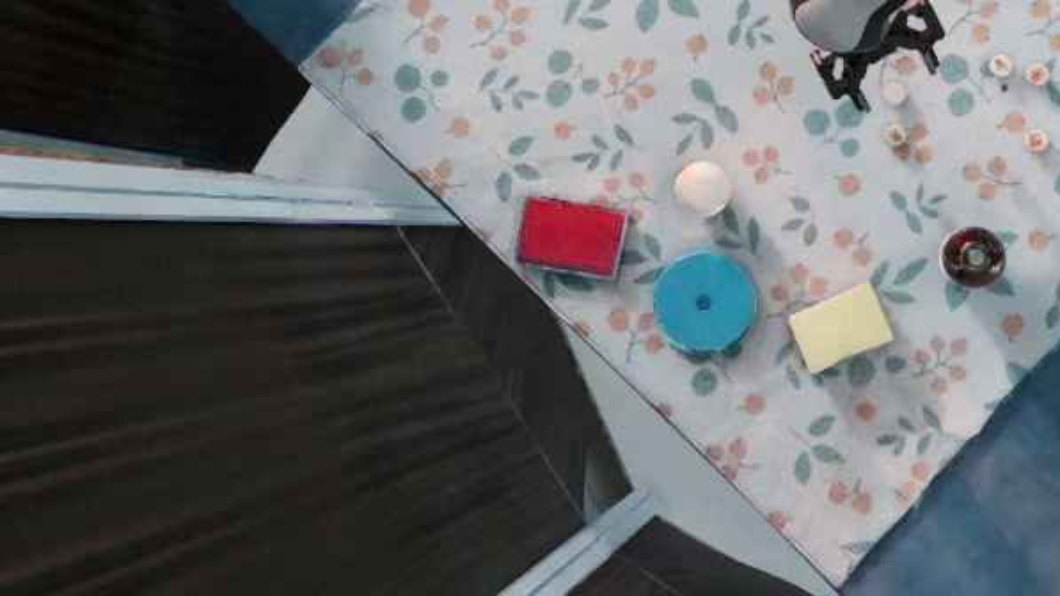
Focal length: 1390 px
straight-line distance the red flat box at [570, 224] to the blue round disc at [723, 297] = 20 centimetres.
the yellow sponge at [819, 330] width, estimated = 7 centimetres.
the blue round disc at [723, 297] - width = 12 centimetres.
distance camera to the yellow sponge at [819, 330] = 155 centimetres.
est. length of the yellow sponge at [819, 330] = 10 centimetres.
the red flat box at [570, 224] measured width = 8 centimetres.
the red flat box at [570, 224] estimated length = 12 centimetres.
